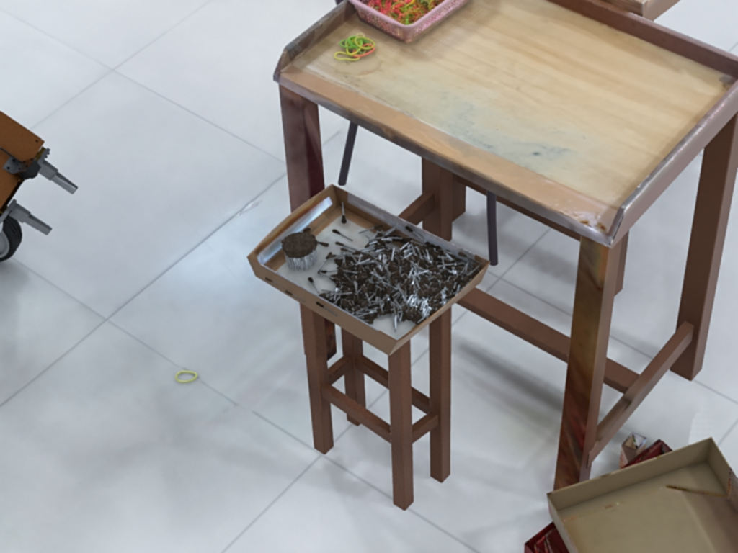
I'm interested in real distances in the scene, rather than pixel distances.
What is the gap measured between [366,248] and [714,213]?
2.192ft

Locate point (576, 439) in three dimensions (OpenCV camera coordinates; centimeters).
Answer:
(37.5, 29.6, 291.8)

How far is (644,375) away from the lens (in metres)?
3.09

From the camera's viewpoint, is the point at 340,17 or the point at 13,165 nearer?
the point at 13,165

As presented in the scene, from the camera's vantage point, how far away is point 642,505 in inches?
114.57

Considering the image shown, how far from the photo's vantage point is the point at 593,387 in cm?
280.4

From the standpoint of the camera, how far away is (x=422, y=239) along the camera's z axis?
2744mm

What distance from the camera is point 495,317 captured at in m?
3.22

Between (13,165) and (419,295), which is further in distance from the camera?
(419,295)

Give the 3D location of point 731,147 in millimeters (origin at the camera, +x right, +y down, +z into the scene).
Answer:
(638, -226, 2830)

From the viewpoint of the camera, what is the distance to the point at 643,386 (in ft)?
10.07

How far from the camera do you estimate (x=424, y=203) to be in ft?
11.29

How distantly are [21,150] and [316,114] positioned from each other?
634 mm

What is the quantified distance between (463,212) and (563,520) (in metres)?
0.96

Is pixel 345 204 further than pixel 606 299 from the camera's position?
Yes

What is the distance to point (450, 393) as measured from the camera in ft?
9.71

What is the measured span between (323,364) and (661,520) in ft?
2.23
